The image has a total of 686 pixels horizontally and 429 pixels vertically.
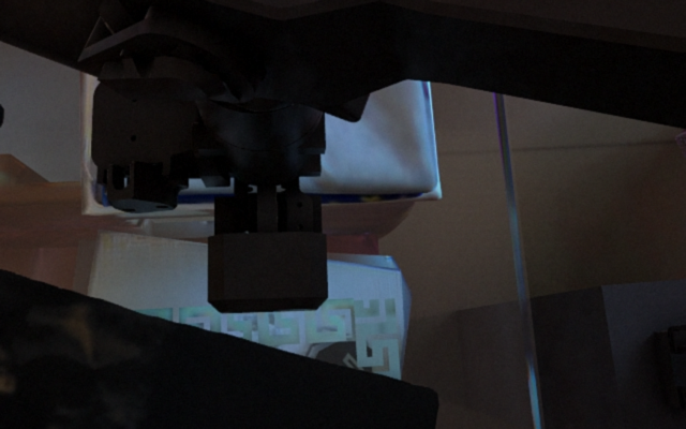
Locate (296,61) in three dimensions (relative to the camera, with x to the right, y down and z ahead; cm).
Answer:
(-1.2, -4.0, 16.3)

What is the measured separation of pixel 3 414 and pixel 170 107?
0.287 metres

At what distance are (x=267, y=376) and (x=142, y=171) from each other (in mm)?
229

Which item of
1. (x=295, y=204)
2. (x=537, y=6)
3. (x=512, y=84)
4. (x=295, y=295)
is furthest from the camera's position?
(x=295, y=204)

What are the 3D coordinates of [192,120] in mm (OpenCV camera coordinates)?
(-71, -44, 298)

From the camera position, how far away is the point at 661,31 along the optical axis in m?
0.125

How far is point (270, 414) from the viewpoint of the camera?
18.30 inches

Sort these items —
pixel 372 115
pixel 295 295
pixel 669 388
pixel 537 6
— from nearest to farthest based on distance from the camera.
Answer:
pixel 537 6
pixel 295 295
pixel 372 115
pixel 669 388

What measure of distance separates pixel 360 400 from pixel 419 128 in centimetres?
20.9

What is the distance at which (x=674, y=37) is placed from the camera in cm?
12.4

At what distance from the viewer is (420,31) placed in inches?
5.92

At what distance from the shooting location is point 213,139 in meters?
0.281

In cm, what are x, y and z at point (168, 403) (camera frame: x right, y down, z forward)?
(-12.7, 13.8, 45.9)

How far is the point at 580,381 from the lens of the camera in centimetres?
56.6

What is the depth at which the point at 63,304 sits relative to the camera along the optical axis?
1.524 ft

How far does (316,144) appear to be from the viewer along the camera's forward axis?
0.934 ft

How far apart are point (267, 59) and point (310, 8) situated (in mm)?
28

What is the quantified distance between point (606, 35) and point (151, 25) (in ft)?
0.357

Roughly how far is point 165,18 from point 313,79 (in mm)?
41

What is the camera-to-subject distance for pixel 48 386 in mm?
453

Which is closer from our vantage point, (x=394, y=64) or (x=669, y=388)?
(x=394, y=64)

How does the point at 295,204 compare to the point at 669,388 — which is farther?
the point at 669,388

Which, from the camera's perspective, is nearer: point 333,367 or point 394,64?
point 394,64
